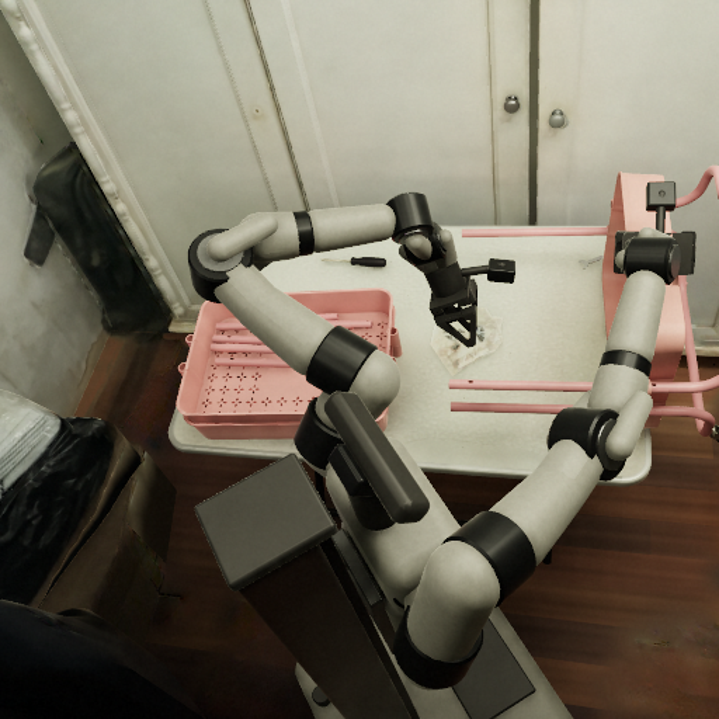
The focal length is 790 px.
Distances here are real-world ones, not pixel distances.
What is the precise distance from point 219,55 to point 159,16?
0.462 ft

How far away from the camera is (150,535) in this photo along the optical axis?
2117mm

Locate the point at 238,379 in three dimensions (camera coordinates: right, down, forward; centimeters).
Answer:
(-24.5, 4.1, 160.5)

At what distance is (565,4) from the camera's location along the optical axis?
56.17 inches

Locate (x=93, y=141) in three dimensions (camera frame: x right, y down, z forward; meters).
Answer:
(-0.657, -0.539, 1.962)

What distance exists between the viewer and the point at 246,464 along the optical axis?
233.9cm

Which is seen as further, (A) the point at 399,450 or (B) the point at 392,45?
(B) the point at 392,45

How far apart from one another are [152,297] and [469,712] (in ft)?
5.127

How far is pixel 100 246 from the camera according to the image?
2.366 meters

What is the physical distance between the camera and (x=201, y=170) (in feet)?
6.508

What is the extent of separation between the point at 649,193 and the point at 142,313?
1827mm

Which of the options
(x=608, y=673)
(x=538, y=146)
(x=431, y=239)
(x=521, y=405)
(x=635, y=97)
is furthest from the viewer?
(x=608, y=673)

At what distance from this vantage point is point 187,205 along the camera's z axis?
82.61 inches

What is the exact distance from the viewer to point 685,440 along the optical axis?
7.042 ft

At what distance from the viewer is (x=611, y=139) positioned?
5.441 feet

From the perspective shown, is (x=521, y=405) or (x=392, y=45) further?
(x=392, y=45)

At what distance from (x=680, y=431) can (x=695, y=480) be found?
0.490 feet

